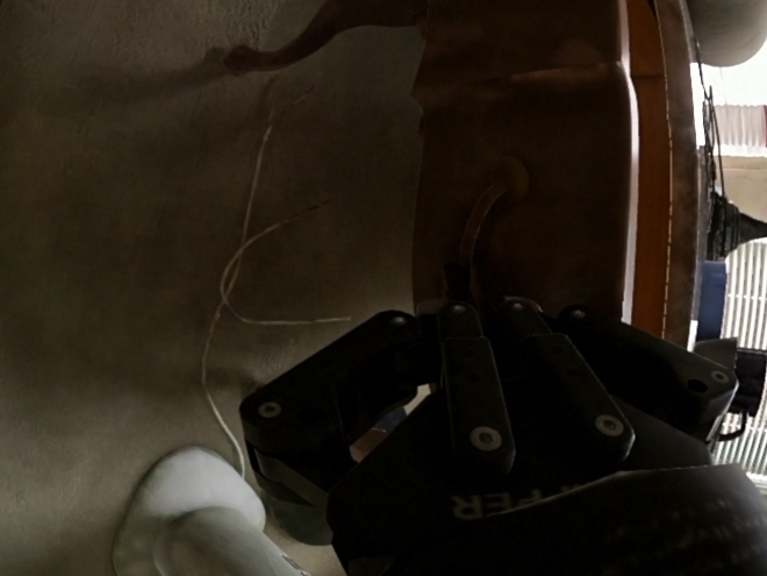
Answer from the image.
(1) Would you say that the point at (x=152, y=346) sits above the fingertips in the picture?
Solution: No.
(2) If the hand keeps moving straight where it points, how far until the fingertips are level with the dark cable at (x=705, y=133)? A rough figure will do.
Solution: Counting only the direction the gripper points, the dark cable at (x=705, y=133) is ahead of the jaw tips by 17 centimetres.
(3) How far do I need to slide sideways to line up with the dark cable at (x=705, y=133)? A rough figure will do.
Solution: Compared with the fingertips, the dark cable at (x=705, y=133) sits off to the side by 26 centimetres right.
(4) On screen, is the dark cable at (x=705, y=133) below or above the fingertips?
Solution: The dark cable at (x=705, y=133) appears above the fingertips in the image.
